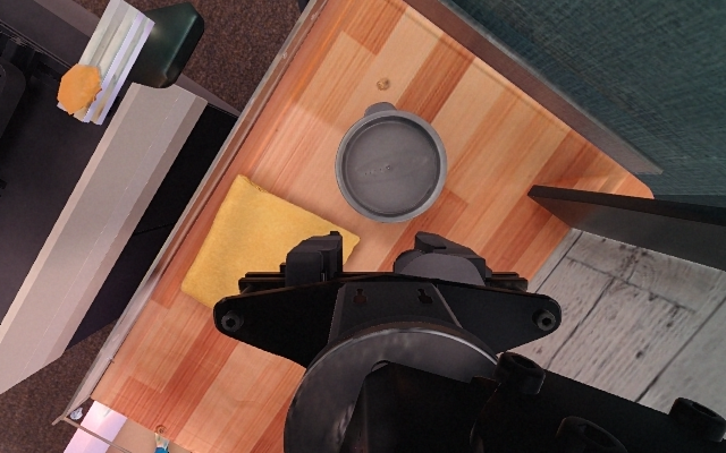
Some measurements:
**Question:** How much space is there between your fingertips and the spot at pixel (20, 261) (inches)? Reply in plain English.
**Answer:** Straight-line range from the fingertips to the spot at pixel (20, 261): 13.5in.

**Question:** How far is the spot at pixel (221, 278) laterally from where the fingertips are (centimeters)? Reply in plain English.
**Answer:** The horizontal offset in the image from the tool tip to the spot at pixel (221, 278) is 11.2cm left.

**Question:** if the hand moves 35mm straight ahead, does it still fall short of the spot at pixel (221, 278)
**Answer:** yes

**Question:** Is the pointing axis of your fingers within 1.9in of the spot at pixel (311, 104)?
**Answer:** no

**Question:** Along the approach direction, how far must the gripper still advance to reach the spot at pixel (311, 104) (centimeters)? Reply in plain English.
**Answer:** The approach depth from the fingertips to the spot at pixel (311, 104) is about 9.9cm.

